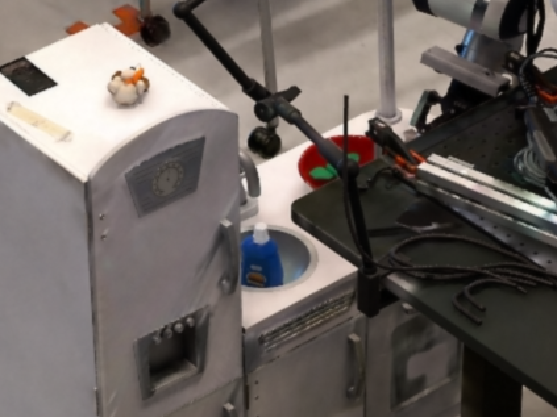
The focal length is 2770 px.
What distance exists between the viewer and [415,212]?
12.199 feet

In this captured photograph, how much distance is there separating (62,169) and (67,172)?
0.012m

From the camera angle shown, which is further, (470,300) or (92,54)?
(92,54)

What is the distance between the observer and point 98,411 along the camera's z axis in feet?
12.789

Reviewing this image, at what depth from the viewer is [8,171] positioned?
12.537 ft

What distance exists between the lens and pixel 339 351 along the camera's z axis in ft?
13.749

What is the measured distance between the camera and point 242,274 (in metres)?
4.137

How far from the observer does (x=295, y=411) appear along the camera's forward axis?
4.190m

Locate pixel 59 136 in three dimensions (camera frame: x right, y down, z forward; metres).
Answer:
(-0.296, -0.098, 3.751)

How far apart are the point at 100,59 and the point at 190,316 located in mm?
383

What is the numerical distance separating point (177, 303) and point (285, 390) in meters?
0.334

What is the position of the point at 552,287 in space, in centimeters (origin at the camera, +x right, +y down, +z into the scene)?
(35.4, 10.2, 358.4)

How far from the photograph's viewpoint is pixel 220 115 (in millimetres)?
3752

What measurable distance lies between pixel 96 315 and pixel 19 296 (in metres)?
0.205

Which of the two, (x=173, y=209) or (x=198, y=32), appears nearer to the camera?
(x=198, y=32)

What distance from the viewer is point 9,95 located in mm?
3832

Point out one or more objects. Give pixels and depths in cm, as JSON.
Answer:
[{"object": "cabinet door", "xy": [327, 375], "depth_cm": 420.0}]

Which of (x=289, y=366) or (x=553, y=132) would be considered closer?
(x=553, y=132)
